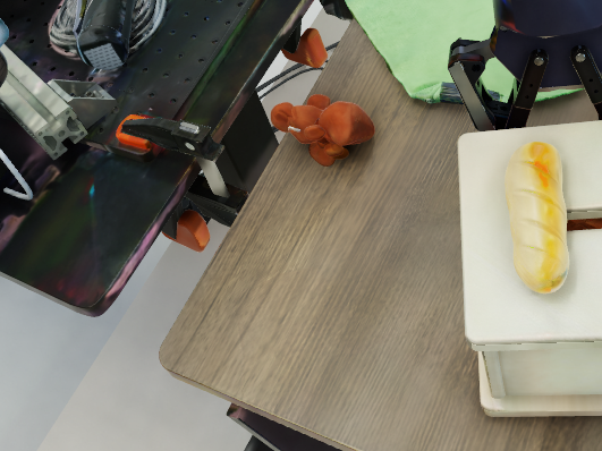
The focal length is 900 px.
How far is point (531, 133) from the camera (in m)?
0.57
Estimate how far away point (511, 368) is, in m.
0.55
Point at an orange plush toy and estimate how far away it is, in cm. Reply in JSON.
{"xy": [301, 121], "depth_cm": 74.1}
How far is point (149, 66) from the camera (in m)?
0.85
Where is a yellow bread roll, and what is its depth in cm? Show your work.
Location: (541, 202)
Opposite edges: (510, 220), (566, 214)
Size in pixels = √((566 - 510)² + (220 - 214)²) = 56 px
True size ≈ 3.2 cm
Distance from the camera = focal length × true size / size in pixels = 900 × 3.2 / 56 = 51.4 cm
